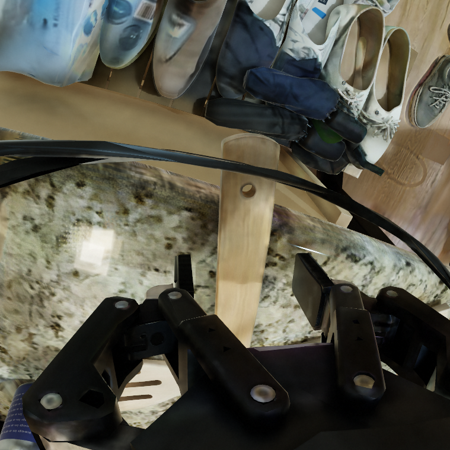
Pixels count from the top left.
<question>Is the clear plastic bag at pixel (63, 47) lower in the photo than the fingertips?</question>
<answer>No.</answer>
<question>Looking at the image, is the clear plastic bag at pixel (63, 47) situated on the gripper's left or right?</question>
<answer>Should be left.</answer>
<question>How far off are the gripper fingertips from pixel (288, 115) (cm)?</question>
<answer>The fingertips are 39.4 cm from pixel (288, 115).</answer>
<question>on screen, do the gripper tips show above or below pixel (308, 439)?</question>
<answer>The gripper tips appear above pixel (308, 439) in the photo.</answer>
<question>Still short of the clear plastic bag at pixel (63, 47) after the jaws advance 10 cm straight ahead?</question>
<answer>yes</answer>
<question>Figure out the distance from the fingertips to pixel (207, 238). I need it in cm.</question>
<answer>Pixel (207, 238) is 2.4 cm away.</answer>
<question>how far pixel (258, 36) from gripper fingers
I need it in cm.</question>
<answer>approx 38.2 cm</answer>
